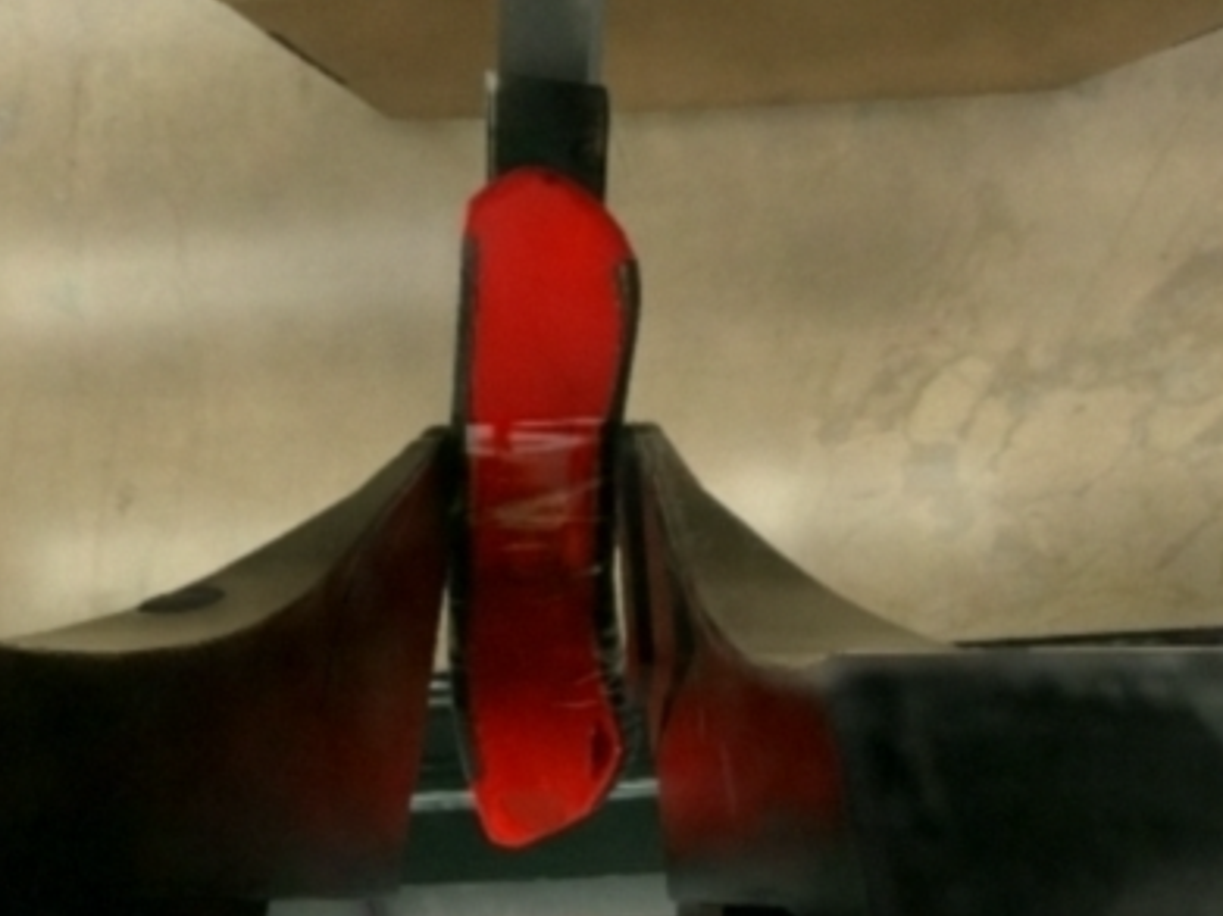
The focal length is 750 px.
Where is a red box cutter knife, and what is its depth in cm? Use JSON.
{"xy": [536, 695], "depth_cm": 15.4}
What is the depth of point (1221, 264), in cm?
31.0
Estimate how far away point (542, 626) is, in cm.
14.8
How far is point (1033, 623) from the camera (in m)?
0.345
